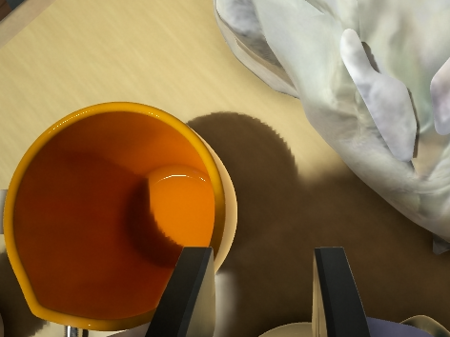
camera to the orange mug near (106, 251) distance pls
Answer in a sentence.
From where the picture was taken, the orange mug near (106, 251) is about 216 millimetres away.

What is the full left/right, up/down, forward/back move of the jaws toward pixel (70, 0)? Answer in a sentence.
Relative to the gripper's fingertips, pixel (70, 0) is positioned 135 millimetres to the left, 86 millimetres up and 203 millimetres forward.

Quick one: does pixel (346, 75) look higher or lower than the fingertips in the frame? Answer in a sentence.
Pixel (346, 75) is higher in the frame.

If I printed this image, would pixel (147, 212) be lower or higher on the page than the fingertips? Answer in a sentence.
Pixel (147, 212) is higher in the image.

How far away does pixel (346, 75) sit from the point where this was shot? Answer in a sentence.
The camera sees pixel (346, 75) at a depth of 148 millimetres.

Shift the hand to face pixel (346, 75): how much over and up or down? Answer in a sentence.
The gripper is lined up with pixel (346, 75) once it moves 26 millimetres to the right and 46 millimetres up.

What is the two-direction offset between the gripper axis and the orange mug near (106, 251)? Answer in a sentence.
The sideways and vertical offset from the gripper's axis to the orange mug near (106, 251) is 83 millimetres to the left and 44 millimetres down.

